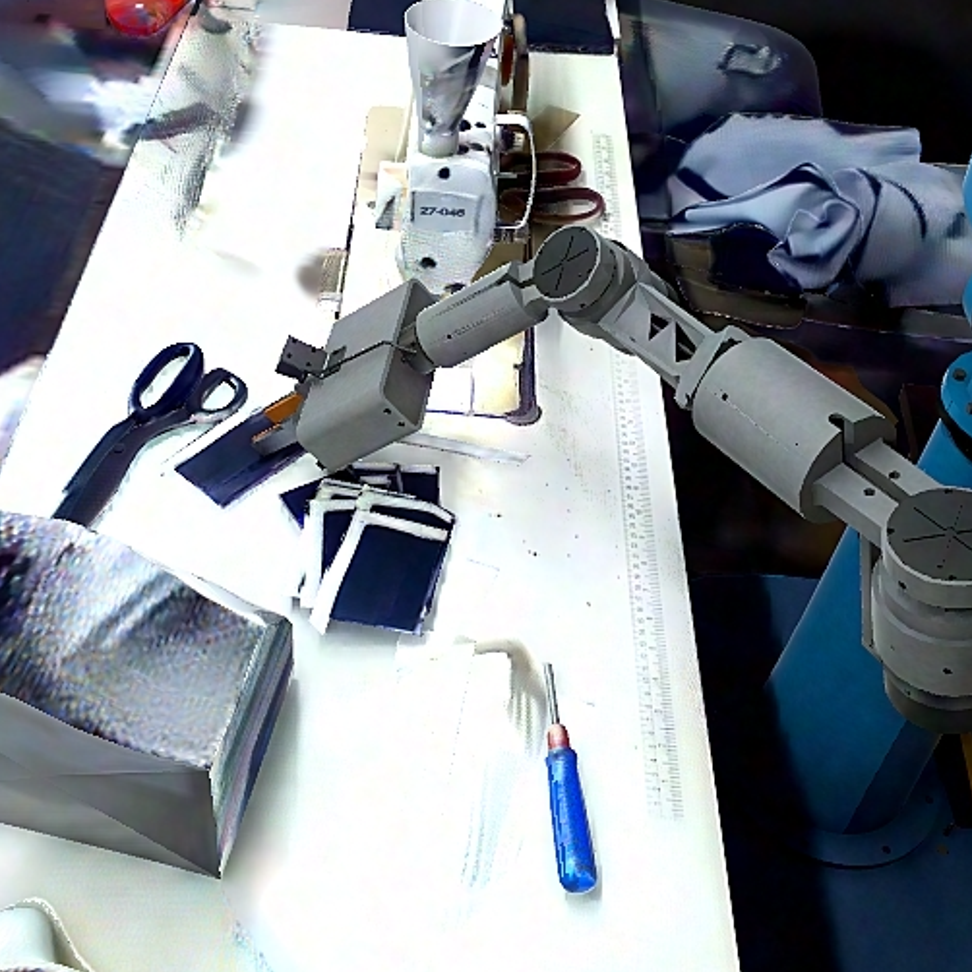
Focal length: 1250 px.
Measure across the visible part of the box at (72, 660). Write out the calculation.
True size ≈ 18.6 cm
Edge pixels: (31, 830), (104, 534)
Size in the image = √((104 − 31)² + (830 − 534)²) = 305 px
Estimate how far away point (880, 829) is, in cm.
131.5
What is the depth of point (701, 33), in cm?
209.8
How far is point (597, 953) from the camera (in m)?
0.724
